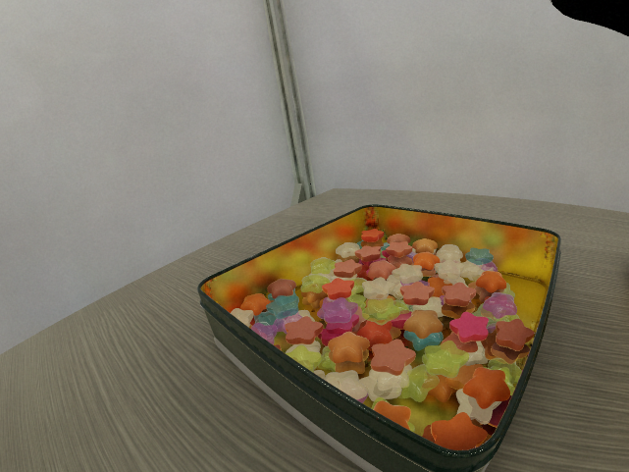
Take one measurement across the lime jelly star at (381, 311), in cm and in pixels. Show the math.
True size ≈ 2.0 cm
Endpoints: (362, 311), (400, 311)
Size in pixels = 400 - 362 = 38 px
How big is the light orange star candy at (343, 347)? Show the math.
True size ≈ 2.0 cm
Endpoints: (328, 348), (369, 346)
Size in pixels = √((369 - 328)² + (348 - 346)²) = 41 px
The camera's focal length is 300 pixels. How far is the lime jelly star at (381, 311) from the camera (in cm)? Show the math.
Depth = focal length · true size / size in pixels = 300 · 2.0 / 38 = 15.8 cm
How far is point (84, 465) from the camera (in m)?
0.090
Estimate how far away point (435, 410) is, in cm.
10.7
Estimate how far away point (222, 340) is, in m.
0.162
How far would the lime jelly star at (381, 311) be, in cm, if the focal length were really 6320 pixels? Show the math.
Depth = focal length · true size / size in pixels = 6320 · 2.0 / 38 = 332.6 cm
